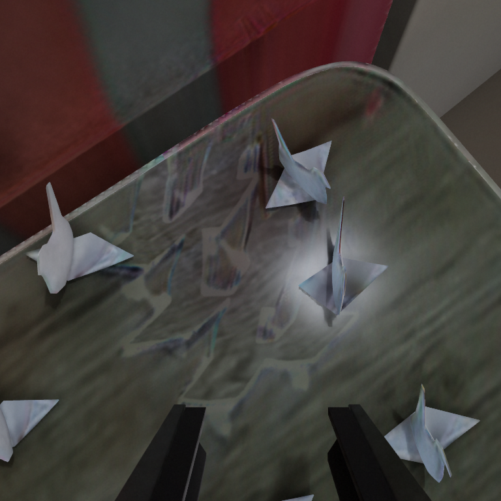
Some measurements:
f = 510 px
* **hand move to the paper crane at (323, 285):** 1.3 inches to the right, 1.7 inches up, 3.7 inches forward
* **the spot at pixel (460, 267) sideways correction:** 4.3 inches to the right
* **the spot at pixel (104, 237) range from camera:** 11.4 inches
* **TCP correction for the spot at pixel (134, 435):** 2.6 inches to the left, 1.3 inches down
